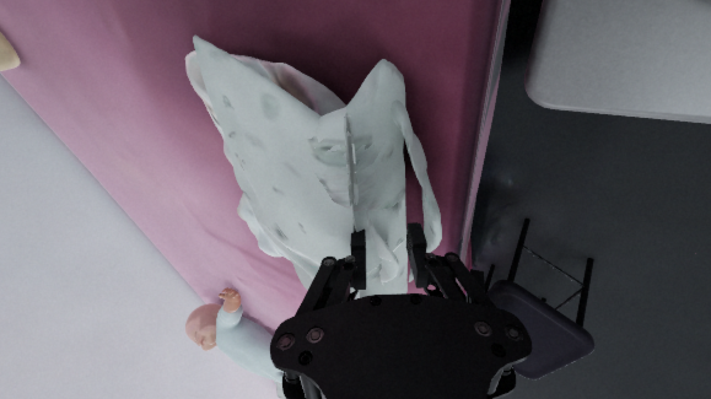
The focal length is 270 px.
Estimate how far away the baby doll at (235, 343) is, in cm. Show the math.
Actual span ≈ 25.3 cm
Edges: (205, 304), (261, 376)
Span in the image = √((261 − 205)² + (376 − 304)²) = 91 px
Distance from the camera = focal length × actual span / span in the image = 270 × 25.3 / 91 = 75.1 cm
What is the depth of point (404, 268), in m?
0.226
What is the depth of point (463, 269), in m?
0.127
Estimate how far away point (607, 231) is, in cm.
85.0
